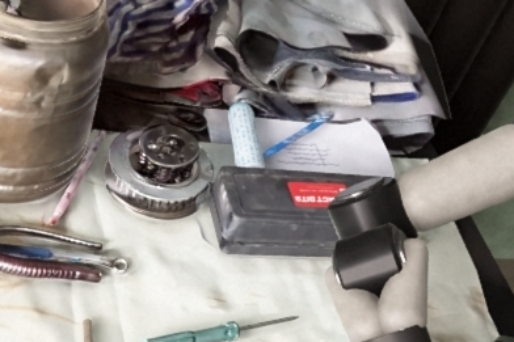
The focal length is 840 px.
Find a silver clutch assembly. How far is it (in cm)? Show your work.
Pixel: (160, 190)
Endpoints: (109, 157), (209, 186)
Size in pixels = sqrt((209 - 109)^2 + (186 - 157)^2) = 104 px
Physical size: about 10.1 cm
Distance from the camera = focal length * physical size / size in pixels = 840 * 10.1 / 104 = 81.6 cm
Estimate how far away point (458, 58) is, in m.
1.49
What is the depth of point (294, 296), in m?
0.80
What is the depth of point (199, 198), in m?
0.85
